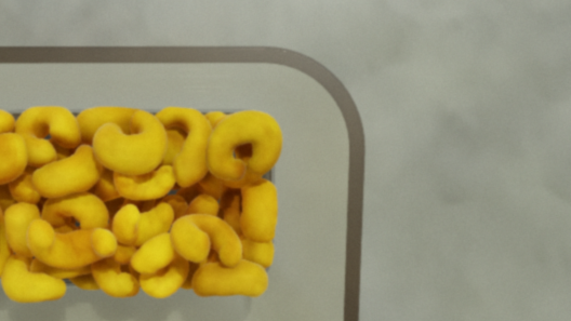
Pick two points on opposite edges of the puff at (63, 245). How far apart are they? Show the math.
Physical size ≈ 3.8 cm
Endpoints: (27, 240), (114, 253)
Apparent size = sqrt((114 - 27)^2 + (253 - 240)^2) = 88 px
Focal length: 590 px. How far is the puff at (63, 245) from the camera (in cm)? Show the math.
Depth = focal length * physical size / apparent size = 590 * 3.8 / 88 = 25.5 cm
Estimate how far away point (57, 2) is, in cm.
28.8
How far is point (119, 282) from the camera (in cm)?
27.3
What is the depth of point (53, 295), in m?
0.271
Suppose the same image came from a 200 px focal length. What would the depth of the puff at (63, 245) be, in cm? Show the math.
Depth = focal length * physical size / apparent size = 200 * 3.8 / 88 = 8.6 cm
